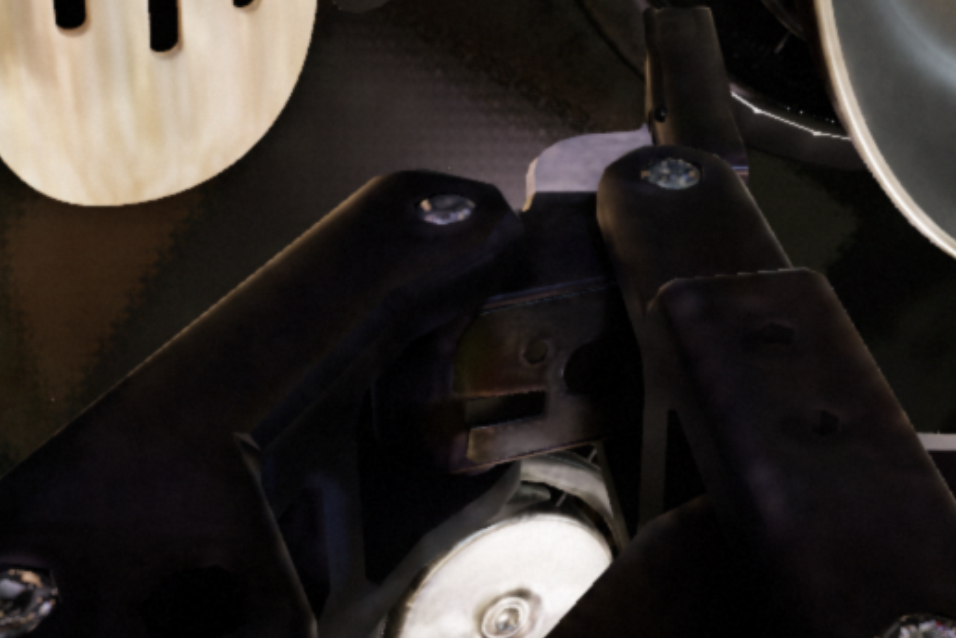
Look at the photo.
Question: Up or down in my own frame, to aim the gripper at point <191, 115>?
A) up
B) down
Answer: B)

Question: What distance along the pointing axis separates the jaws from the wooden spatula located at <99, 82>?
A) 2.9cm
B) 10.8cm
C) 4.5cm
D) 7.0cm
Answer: D)

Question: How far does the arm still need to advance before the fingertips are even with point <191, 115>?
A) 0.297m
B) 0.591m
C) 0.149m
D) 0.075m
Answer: D)

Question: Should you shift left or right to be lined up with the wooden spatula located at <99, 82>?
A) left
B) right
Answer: A)

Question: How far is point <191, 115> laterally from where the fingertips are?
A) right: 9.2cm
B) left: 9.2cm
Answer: B)

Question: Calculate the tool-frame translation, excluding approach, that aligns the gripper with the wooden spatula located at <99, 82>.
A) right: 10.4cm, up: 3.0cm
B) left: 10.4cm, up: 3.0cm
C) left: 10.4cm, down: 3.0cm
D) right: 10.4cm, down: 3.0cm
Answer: C)

